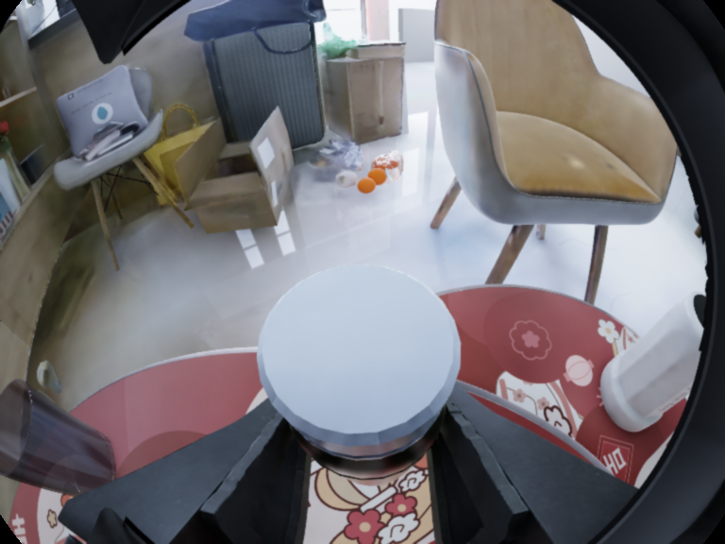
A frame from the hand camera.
Depth-wise, of the spot at [444, 161] and the small bottle seen at [361, 370], the nearer is the small bottle seen at [361, 370].
Depth-wise, of the spot at [167, 257] and the spot at [39, 295], the nearer is the spot at [39, 295].
Depth-wise, of the spot at [690, 356] and the armchair seen at [527, 110], the nearer is the spot at [690, 356].
Depth-wise, of the spot at [160, 371] and the spot at [534, 421], the nearer is the spot at [534, 421].
The camera depth at the spot at [551, 61] is 54.0 centimetres.
